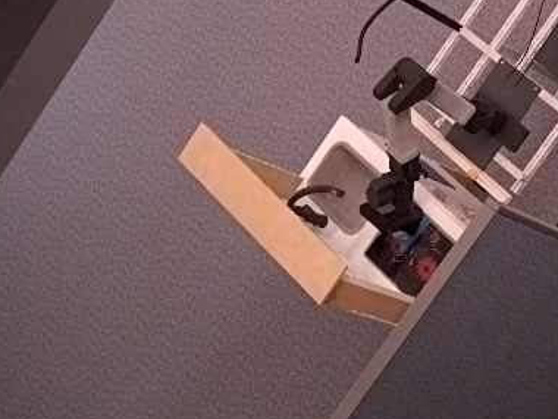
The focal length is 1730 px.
(1) Point x=313, y=272 is how far from the camera?
Solution: 13.3 feet
(2) Point x=102, y=294 is how far from the camera?
Solution: 19.8 feet
(3) Point x=432, y=418 is how far from the camera?
Solution: 14.1 feet
(4) Point x=499, y=334 is how far from the camera?
Solution: 14.0 feet
